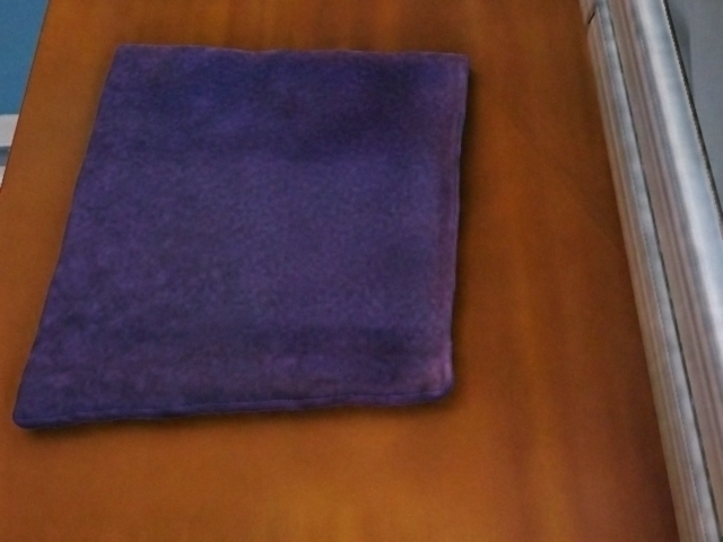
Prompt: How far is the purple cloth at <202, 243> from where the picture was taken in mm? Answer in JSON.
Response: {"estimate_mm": 193}

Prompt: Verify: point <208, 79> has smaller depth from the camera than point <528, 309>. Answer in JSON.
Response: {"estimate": false}

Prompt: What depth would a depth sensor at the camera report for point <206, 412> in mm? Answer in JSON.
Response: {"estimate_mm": 175}

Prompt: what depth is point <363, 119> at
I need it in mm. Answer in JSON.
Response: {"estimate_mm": 207}

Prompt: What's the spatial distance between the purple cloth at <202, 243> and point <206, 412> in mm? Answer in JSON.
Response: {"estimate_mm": 44}

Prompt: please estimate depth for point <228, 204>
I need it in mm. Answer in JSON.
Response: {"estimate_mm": 197}

